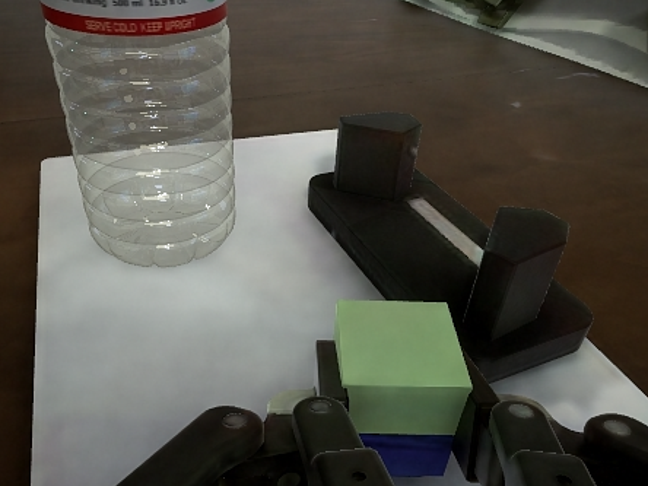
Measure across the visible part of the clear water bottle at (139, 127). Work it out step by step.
Real size ≈ 6.1 cm
Edge pixels: (67, 130), (231, 124)
Size in pixels = √((231 - 67)² + (130 - 124)²) = 164 px
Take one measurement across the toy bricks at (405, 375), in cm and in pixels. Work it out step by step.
Real size ≈ 5.0 cm
Edge pixels: (391, 300), (424, 475)
Size in pixels = √((424 - 391)² + (475 - 300)²) = 178 px
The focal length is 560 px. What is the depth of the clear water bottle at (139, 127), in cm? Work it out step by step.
Distance = focal length × real size / size in pixels = 560 × 6.1 / 164 = 20.8 cm
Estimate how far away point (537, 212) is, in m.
0.197
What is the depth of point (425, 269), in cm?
22.5
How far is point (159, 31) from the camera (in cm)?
17.8
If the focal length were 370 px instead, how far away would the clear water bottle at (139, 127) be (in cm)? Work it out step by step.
Distance = focal length × real size / size in pixels = 370 × 6.1 / 164 = 13.8 cm
